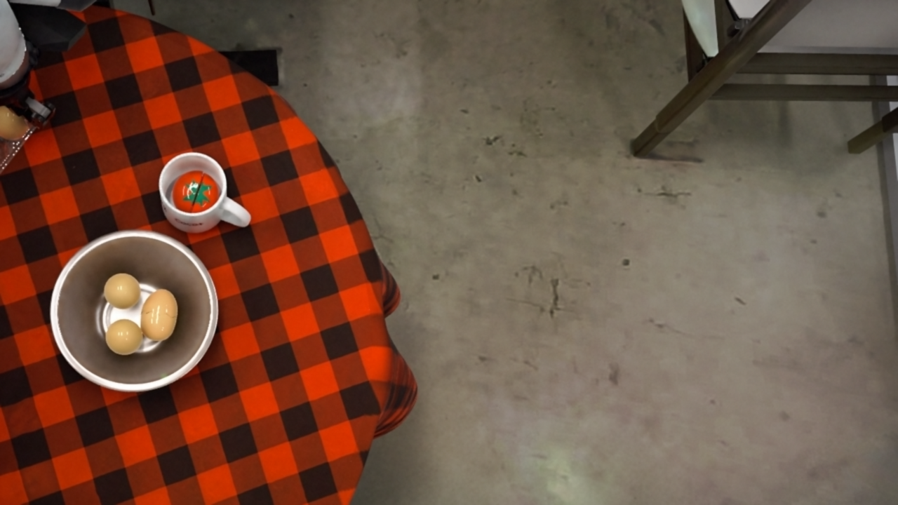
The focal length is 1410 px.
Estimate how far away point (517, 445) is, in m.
2.583
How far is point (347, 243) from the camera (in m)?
1.855
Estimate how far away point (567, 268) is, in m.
2.666
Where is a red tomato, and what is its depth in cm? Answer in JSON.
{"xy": [179, 198], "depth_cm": 178.2}
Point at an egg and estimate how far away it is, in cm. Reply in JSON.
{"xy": [125, 285], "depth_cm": 173.5}
